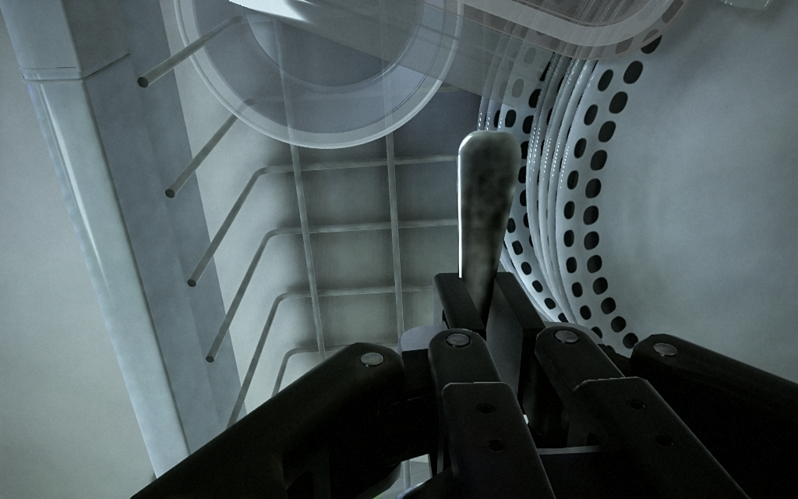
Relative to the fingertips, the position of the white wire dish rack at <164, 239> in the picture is higher.
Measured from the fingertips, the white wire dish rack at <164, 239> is 9.5 centimeters away.
